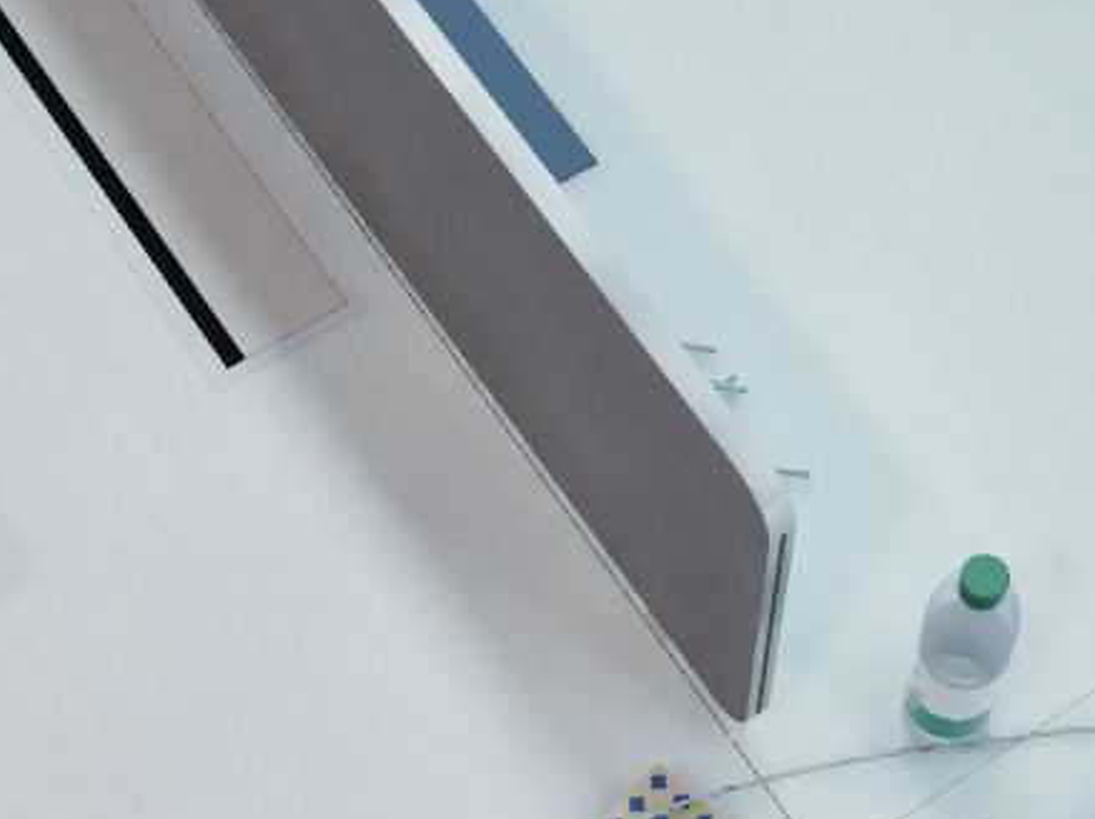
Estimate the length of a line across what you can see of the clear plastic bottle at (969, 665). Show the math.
Physical size ≈ 5.7 cm
Opposite edges: (915, 649), (1004, 676)
Size in the image = √((1004 − 915)² + (676 − 649)²) = 93 px
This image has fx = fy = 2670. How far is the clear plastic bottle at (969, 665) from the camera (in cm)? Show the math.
Distance = focal length × physical size ÷ size in the image = 2670 × 5.7 ÷ 93 = 163.6 cm
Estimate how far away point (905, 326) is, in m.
1.862
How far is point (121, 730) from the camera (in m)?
1.683
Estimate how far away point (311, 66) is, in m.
1.732
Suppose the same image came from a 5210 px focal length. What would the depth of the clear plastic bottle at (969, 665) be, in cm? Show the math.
Distance = focal length × physical size ÷ size in the image = 5210 × 5.7 ÷ 93 = 319.3 cm
